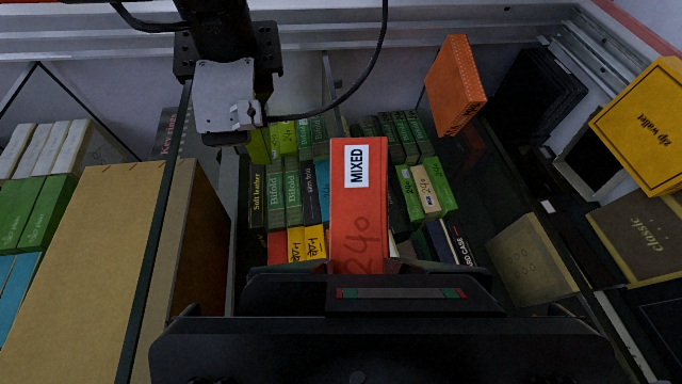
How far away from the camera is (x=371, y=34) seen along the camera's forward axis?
46.0 cm

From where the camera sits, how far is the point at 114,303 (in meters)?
0.299

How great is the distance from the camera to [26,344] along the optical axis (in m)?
0.275

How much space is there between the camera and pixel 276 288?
0.081 meters

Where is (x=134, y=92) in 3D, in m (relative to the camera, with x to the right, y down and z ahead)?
(-0.357, -0.173, 0.492)

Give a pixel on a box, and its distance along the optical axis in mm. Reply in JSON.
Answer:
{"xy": [359, 178], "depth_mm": 150}

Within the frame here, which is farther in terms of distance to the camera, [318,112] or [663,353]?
[663,353]

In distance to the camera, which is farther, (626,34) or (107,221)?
(626,34)

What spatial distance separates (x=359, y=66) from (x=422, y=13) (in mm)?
128

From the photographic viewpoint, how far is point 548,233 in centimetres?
30.9

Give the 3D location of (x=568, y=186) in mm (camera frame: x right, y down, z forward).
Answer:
(397, -10, 496)

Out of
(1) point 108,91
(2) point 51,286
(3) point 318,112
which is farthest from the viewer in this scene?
(1) point 108,91

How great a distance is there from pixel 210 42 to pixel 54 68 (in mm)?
384

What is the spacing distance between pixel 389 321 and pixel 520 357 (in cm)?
2.9

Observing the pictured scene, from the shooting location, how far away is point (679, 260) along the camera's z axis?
349 mm

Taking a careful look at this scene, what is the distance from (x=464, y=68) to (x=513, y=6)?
0.173m

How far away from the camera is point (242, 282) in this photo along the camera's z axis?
1.748ft

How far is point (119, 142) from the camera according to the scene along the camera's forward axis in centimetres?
58.3
